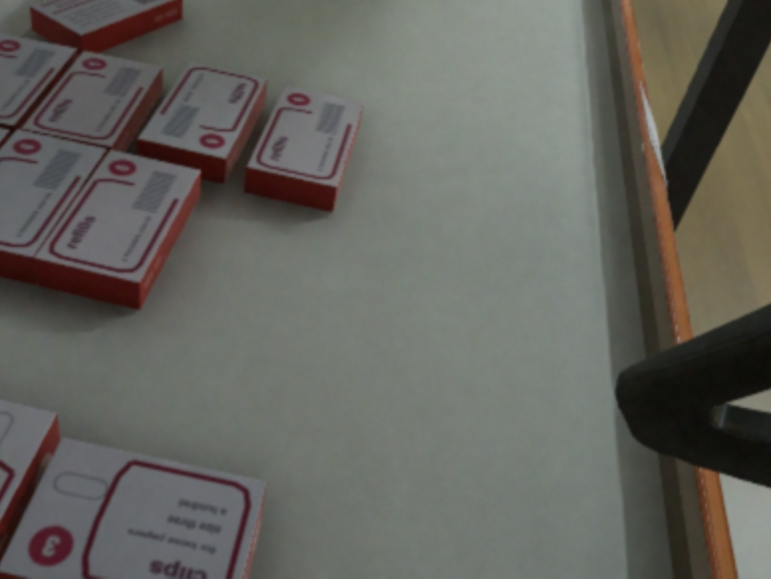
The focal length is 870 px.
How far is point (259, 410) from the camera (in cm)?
26.7
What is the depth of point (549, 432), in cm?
27.6
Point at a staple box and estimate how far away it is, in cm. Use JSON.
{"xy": [124, 213], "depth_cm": 30.8}
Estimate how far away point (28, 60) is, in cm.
37.7
